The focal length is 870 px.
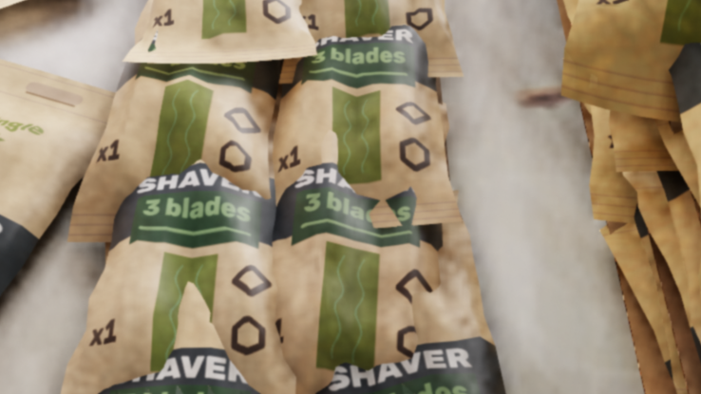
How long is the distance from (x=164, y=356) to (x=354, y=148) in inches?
3.60

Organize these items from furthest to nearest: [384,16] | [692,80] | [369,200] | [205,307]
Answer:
[384,16]
[369,200]
[205,307]
[692,80]

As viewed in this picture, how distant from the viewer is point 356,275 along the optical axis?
26.2 centimetres

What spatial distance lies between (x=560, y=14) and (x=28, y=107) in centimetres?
21.2

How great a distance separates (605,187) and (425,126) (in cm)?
6.2

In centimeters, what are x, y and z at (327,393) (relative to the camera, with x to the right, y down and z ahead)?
(-0.7, 5.6, 24.7)

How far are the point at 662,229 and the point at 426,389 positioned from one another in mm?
83

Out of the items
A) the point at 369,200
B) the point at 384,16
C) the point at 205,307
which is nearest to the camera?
the point at 205,307

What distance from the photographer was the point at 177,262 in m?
0.265

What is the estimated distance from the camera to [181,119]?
0.953 feet

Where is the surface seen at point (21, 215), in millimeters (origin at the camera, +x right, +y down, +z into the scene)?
(-109, 6, 287)

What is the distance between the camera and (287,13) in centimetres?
32.0

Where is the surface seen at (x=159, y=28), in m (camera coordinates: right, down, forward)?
(-0.070, -0.062, 0.319)

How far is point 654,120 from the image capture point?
0.834 feet

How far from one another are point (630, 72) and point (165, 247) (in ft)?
0.478

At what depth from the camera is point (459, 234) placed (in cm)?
28.6

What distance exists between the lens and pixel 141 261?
261mm

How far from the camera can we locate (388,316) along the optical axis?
0.835 ft

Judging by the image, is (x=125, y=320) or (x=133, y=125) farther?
(x=133, y=125)

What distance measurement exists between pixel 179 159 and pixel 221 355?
7.2 centimetres

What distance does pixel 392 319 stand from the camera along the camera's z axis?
0.254 meters

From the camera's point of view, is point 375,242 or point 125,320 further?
point 375,242
